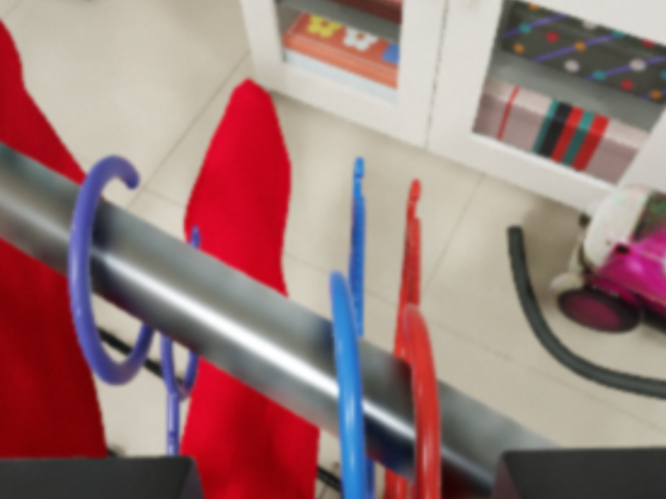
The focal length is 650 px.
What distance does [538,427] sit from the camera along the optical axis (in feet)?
3.512

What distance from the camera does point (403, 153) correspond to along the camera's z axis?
1326 millimetres

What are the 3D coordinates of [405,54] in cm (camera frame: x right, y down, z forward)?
(12.3, -33.1, 109.5)

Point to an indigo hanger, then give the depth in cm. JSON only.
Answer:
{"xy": [110, 369], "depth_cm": 16.8}

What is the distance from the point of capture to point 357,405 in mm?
131

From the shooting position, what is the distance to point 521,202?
1.263m

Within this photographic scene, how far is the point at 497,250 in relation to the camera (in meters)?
1.218

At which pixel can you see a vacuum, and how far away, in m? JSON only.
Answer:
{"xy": [662, 279], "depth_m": 0.963}

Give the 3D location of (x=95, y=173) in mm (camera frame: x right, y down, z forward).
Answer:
(-60, -20, 164)

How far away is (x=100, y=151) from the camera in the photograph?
4.460ft

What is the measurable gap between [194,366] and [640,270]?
0.876 m

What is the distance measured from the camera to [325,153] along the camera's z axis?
4.376 feet

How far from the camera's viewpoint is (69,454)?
1.558 feet
